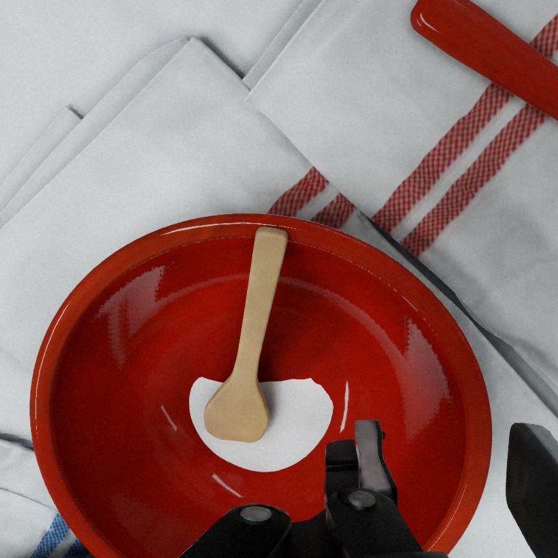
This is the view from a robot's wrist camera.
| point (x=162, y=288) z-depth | 249 millimeters |
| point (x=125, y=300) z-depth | 241 millimeters |
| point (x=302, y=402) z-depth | 284 millimeters |
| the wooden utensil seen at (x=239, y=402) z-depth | 270 millimeters |
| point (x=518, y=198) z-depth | 251 millimeters |
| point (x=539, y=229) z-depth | 255 millimeters |
